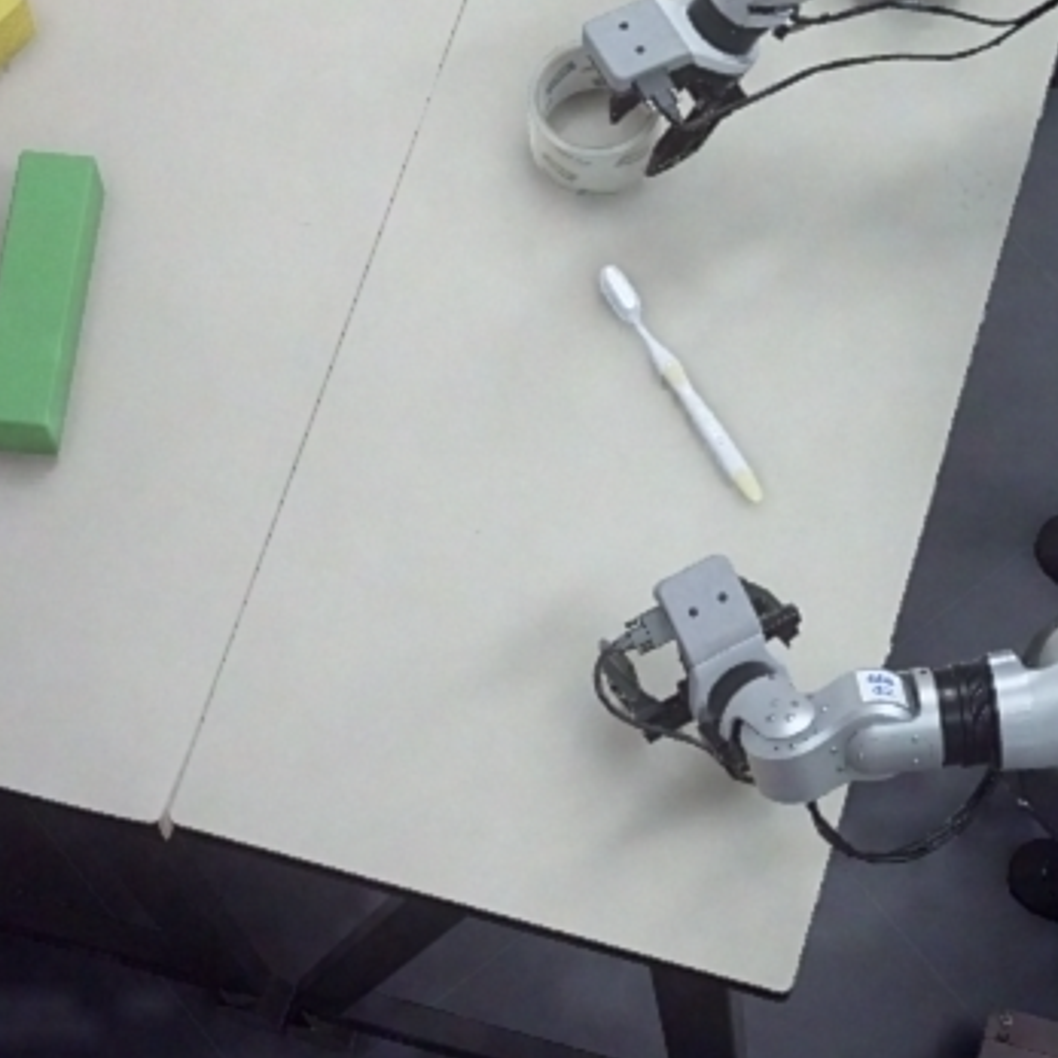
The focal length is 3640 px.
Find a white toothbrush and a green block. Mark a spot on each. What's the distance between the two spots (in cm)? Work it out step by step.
White toothbrush: at (614, 288), depth ≈ 236.9 cm
Green block: at (47, 184), depth ≈ 235.1 cm
Offset across the image ≈ 37.1 cm
Depth offset = 236.9 - 235.1 = 1.8 cm
Total distance = √(offset across the image² + depth offset²) = √(37.1² + 1.8²) = 37.1 cm
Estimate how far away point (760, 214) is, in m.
2.414
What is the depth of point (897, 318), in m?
2.388
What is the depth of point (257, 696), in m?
2.272
